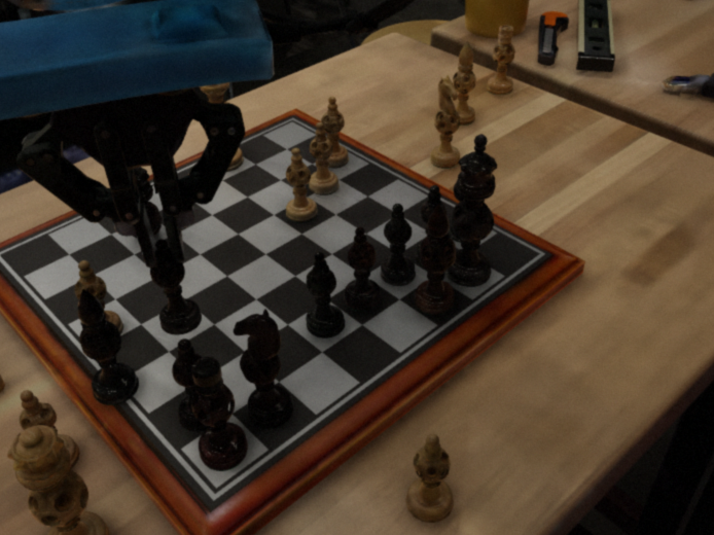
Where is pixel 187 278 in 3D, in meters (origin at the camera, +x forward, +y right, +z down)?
(0.595, -0.138, 0.009)

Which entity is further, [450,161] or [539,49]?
[539,49]

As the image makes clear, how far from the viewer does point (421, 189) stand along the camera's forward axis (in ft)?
2.232

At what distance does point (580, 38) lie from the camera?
0.925 m

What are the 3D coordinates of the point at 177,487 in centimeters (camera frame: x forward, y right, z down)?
(44.8, -11.0, 13.4)

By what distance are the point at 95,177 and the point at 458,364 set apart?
438 millimetres

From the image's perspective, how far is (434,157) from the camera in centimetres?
74.1

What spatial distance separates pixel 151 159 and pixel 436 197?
230 millimetres

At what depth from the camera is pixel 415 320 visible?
550mm

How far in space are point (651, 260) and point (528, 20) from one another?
523mm

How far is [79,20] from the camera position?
31.6 centimetres

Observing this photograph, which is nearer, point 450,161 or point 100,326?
point 100,326

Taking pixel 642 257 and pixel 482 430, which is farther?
pixel 642 257

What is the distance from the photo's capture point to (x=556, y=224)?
0.666 m

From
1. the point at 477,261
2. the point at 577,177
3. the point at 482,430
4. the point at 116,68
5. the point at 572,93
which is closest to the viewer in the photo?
the point at 116,68

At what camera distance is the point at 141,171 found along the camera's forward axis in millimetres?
600

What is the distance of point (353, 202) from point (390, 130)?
0.553 feet

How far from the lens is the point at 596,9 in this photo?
99.5 centimetres

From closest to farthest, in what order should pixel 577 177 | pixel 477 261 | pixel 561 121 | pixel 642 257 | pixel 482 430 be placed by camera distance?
1. pixel 482 430
2. pixel 477 261
3. pixel 642 257
4. pixel 577 177
5. pixel 561 121

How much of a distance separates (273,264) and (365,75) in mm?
393

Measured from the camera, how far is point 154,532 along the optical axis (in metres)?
0.446

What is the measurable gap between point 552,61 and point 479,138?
18.02 inches

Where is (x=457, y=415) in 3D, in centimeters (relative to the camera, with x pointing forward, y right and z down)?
(50.7, 6.9, 10.2)
